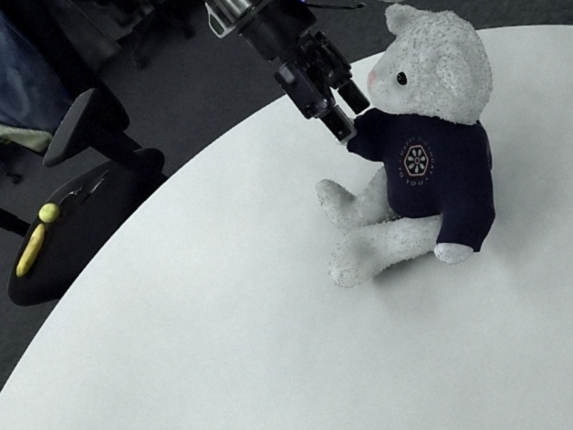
If I'm looking through this camera, how far away is the white stuffed toy at pixel (431, 156)?
The white stuffed toy at pixel (431, 156) appears at a camera distance of 570mm.
Does the camera see the surface at (506, 374) from a shorter distance than the surface at (521, 110)? Write 1 for yes and 0 for no.
1
Between the surface at (269, 257) and the surface at (152, 167), what's closest to the camera?
From the camera's viewpoint, the closer of the surface at (269, 257) and the surface at (152, 167) is the surface at (269, 257).
In terms of depth, which comes first from the camera: the surface at (278, 267) or the surface at (88, 279)?
In the comparison between the surface at (278, 267) and the surface at (88, 279), the closer to the camera is the surface at (278, 267).
If you measured straight from the surface at (152, 167) to the white stuffed toy at pixel (431, 156) with a ruler, what would you get?
From the surface at (152, 167) to the white stuffed toy at pixel (431, 156) it is 1143mm.
Determine whether the surface at (342, 408) is located at a distance greater than 1000mm from the camera. Write 1 for yes and 0 for no.
0
